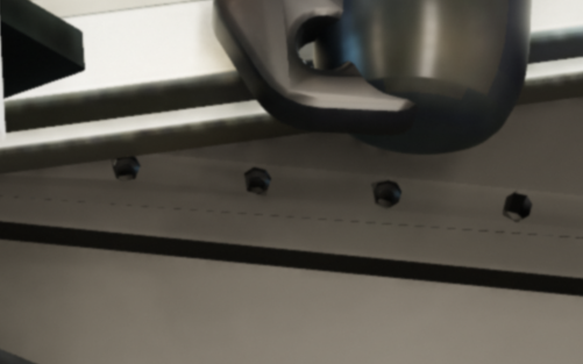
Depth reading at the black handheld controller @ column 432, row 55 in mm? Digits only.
484
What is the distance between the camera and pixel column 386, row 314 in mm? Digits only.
566
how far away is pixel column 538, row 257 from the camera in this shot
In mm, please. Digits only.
557
